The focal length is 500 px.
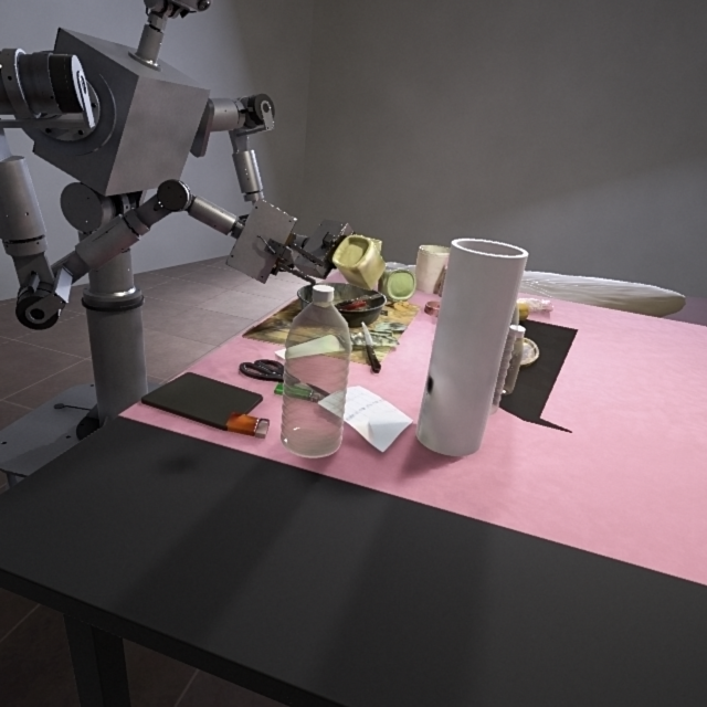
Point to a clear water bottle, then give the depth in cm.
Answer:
(306, 407), 66.0 cm

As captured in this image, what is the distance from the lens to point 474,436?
73.4 cm

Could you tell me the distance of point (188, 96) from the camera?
1100mm

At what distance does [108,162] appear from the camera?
39.00 inches

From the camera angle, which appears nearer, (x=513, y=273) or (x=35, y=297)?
(x=513, y=273)

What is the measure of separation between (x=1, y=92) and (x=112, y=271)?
56.7 cm

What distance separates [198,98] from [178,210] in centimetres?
40.3

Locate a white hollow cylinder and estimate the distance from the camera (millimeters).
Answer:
(483, 306), 645 millimeters

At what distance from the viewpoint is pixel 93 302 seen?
121.6 centimetres

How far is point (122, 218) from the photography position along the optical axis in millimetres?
893

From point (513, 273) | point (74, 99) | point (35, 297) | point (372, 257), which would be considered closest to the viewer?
point (513, 273)

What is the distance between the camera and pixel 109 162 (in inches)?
38.98

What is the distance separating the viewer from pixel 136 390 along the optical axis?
4.425 ft

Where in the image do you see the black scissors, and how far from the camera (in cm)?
(259,367), 91.7 cm

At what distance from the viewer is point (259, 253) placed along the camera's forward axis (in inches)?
38.51

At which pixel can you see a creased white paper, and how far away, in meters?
[361,403], 0.821 meters

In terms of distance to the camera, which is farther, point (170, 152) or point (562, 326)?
point (562, 326)

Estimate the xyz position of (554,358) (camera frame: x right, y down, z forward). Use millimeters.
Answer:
(451, 11, 1125)

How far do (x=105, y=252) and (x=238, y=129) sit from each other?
2.498 ft

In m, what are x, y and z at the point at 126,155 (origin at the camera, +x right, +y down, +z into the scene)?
(-0.459, -0.401, 1.011)

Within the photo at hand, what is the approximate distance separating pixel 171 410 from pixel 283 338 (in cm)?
35.4
